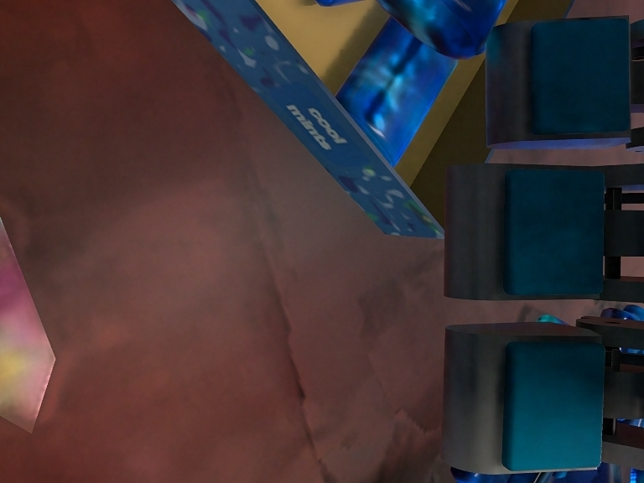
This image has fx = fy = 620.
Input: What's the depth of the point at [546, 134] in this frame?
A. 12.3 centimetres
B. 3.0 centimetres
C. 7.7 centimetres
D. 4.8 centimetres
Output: A. 12.3 centimetres
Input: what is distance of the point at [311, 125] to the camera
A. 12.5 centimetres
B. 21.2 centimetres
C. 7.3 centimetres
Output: B. 21.2 centimetres
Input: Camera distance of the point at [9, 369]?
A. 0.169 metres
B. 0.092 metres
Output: A. 0.169 metres
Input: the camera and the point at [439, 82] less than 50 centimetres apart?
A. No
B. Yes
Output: B. Yes
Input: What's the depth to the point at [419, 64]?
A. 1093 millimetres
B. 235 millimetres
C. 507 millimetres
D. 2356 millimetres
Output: B. 235 millimetres
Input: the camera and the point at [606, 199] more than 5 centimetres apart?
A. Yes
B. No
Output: A. Yes
